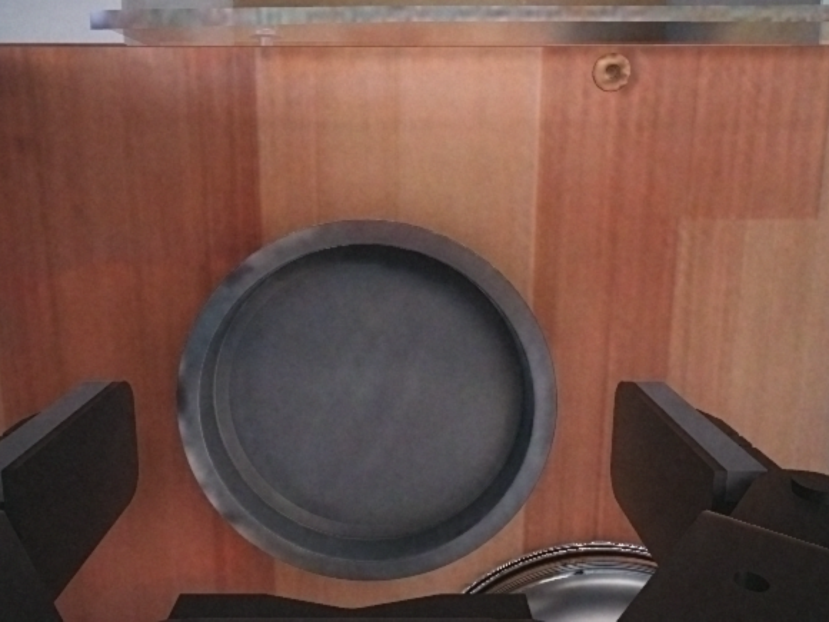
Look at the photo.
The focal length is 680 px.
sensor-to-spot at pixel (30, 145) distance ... 14.1 cm
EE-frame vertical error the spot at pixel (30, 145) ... up: 5.1 cm
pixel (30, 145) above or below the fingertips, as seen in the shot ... above
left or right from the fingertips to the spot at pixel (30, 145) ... left
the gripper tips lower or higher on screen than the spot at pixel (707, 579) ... higher
